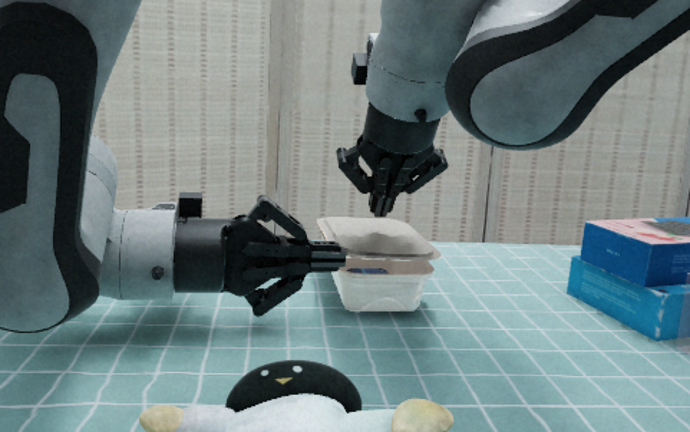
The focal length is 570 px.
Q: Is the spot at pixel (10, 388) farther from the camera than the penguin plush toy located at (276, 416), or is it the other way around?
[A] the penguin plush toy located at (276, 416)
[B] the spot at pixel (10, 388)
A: B
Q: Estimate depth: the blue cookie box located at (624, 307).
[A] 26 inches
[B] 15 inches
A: A
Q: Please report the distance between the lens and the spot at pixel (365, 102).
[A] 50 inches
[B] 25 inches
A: A
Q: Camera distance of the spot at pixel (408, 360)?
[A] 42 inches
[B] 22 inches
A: B
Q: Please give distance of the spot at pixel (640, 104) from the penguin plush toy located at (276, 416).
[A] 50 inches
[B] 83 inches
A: A
